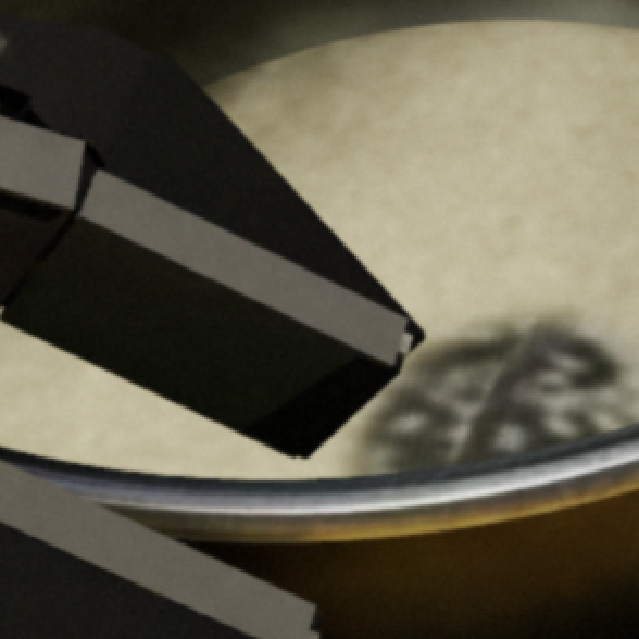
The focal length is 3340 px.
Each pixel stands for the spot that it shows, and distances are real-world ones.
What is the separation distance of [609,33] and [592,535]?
7.39 inches

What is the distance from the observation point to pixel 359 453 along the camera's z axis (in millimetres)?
469

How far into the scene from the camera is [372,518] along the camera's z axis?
331mm

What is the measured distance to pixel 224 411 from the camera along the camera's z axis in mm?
362

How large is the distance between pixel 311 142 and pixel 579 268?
0.165 ft

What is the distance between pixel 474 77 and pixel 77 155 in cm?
18.5

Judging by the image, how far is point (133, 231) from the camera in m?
0.34

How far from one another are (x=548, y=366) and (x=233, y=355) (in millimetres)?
130

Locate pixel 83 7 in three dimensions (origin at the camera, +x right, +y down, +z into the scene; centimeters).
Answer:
(-3.7, -4.8, 51.8)

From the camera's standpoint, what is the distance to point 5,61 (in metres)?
0.34

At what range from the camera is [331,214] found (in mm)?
501

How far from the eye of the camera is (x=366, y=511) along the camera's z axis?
33.1 cm

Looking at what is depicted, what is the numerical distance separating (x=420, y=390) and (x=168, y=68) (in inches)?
5.31

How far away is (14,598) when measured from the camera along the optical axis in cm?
31.8

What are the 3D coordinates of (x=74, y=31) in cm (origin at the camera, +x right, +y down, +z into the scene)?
(-2.5, -3.0, 34.6)

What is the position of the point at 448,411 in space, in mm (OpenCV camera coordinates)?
(18, 13, 472)

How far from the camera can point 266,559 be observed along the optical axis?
34.6cm
